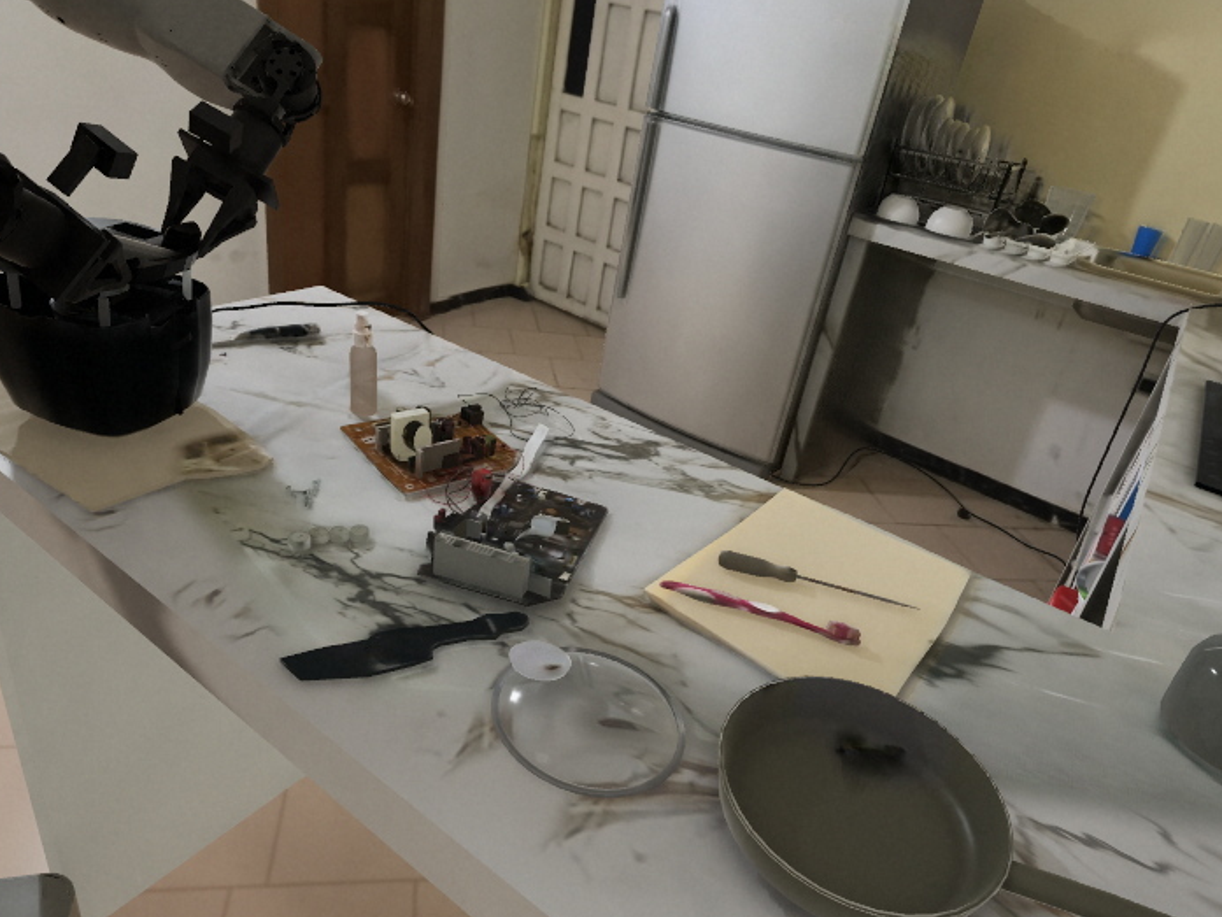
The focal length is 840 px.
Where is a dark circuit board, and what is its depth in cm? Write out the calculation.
Pixel: (525, 540)
Opposite edges: (433, 516), (580, 562)
Apparent size = √((580 - 433)² + (562 - 516)²) = 154 px
Actual size ≈ 14.7 cm
Depth = focal length × actual size / apparent size = 840 × 14.7 / 154 = 80.2 cm
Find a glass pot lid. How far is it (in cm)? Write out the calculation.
Pixel: (589, 717)
Opposite edges: (493, 690), (683, 754)
Apparent size = √((683 - 493)² + (754 - 690)²) = 200 px
Actual size ≈ 15.2 cm
Depth = focal length × actual size / apparent size = 840 × 15.2 / 200 = 63.8 cm
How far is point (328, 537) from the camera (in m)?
0.793
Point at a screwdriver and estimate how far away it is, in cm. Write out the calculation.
Pixel: (738, 561)
Opposite edges: (719, 557), (916, 607)
Apparent size = √((916 - 719)² + (607 - 557)²) = 203 px
Actual size ≈ 19.8 cm
Depth = focal length × actual size / apparent size = 840 × 19.8 / 203 = 81.9 cm
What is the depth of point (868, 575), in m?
0.864
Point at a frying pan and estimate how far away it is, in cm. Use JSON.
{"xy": [921, 800], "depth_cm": 61.5}
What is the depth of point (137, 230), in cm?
91.6
